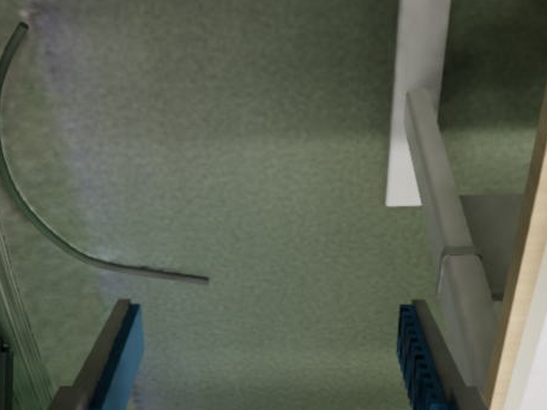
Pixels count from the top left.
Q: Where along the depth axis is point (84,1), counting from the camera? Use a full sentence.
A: As far as I can tell, point (84,1) is 92.3 cm from the camera.
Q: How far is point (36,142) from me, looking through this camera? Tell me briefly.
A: The camera depth at point (36,142) is 104.8 cm.
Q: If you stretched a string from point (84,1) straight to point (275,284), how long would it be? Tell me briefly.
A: Going straight from point (84,1) to point (275,284) covers 54.3 cm.
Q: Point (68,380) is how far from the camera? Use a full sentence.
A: In this image, the depth of point (68,380) is roughly 137.0 cm.
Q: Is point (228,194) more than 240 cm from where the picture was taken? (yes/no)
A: No.
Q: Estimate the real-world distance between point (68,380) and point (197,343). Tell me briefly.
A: Between point (68,380) and point (197,343), the distance is 26.6 cm.
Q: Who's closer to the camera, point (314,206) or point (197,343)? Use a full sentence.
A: Between point (314,206) and point (197,343), the one more in the foreground is point (314,206).
